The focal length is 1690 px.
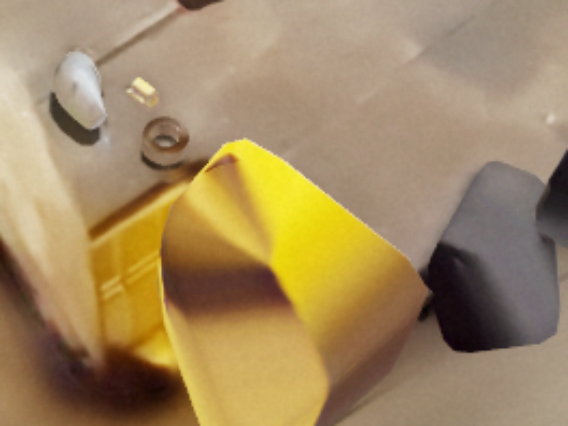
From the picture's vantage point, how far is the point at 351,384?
147.2 centimetres

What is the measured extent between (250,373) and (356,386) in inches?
4.37

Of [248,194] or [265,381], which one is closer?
[265,381]

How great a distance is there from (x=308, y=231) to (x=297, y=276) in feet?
0.16

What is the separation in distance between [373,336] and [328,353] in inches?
1.73

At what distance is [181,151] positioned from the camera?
65.32 inches

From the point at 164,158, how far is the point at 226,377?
309 millimetres

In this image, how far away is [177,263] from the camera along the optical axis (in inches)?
58.28

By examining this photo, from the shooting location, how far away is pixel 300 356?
1.44 metres

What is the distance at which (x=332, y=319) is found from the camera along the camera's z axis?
146.8 centimetres

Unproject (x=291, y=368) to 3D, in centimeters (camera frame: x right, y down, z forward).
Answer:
(0.6, 13.2, 143.6)

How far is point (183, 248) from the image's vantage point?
4.878 feet

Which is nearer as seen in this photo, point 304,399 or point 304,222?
point 304,399

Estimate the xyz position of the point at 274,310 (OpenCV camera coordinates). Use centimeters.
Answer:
(-0.8, 8.5, 146.5)

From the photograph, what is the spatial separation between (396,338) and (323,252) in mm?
99

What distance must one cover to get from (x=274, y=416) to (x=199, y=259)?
0.16 metres

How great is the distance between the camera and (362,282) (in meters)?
1.49

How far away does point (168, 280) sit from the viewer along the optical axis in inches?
59.07

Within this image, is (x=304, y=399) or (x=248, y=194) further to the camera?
(x=248, y=194)

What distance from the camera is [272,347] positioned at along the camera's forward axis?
1.45 metres

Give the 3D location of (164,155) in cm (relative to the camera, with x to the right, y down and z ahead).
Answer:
(-11.7, -5.6, 165.3)
